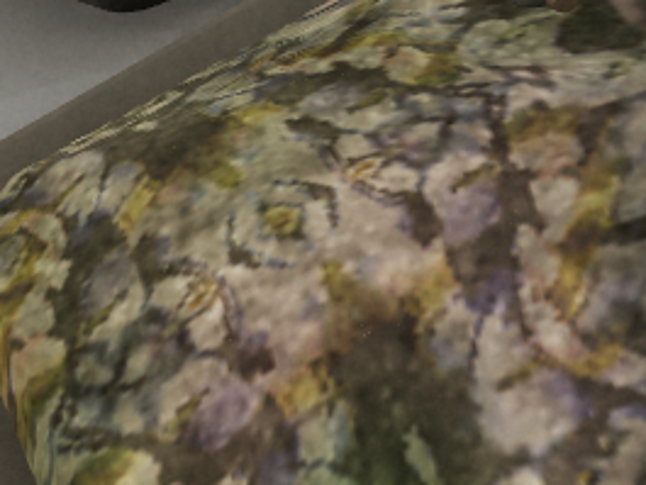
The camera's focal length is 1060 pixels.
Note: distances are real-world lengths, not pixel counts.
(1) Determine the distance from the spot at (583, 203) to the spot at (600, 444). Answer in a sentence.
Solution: The distance is about 31 mm.
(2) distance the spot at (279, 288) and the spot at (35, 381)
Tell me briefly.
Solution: Best guess: 35 mm.
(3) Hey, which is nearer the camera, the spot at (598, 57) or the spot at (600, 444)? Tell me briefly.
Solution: Closer: the spot at (600, 444)
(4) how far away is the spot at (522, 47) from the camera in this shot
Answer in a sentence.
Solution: The depth is 155 mm.
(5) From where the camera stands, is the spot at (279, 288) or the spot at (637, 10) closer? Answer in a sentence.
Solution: That's the spot at (279, 288).
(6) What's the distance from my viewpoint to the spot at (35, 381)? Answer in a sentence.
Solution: It's 135 mm away.
